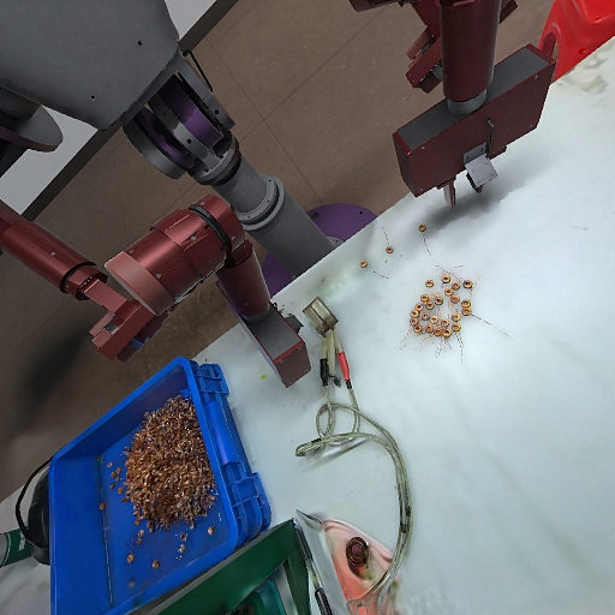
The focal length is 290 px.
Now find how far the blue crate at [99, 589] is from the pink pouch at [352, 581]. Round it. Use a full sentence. The real-world distance between the pink pouch at [352, 581] and the blue crate at [99, 589] is approximately 21 inches.
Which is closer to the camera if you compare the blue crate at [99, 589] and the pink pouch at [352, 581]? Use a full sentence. Between the blue crate at [99, 589] and the pink pouch at [352, 581], the one that comes first in depth is the pink pouch.
